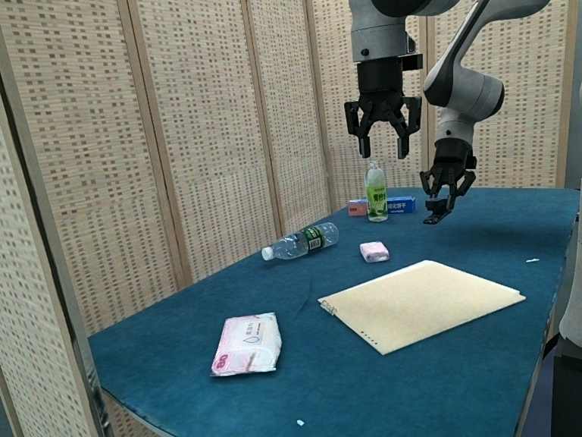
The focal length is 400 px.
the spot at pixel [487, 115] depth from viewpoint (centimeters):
93.3
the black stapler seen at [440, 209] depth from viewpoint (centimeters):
93.9
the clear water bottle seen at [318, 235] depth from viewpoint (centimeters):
104.2
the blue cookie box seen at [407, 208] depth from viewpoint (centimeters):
130.0
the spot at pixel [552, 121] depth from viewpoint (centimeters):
148.5
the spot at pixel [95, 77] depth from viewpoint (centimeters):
100.1
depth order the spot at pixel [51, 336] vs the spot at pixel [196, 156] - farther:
spot at pixel [196, 156]
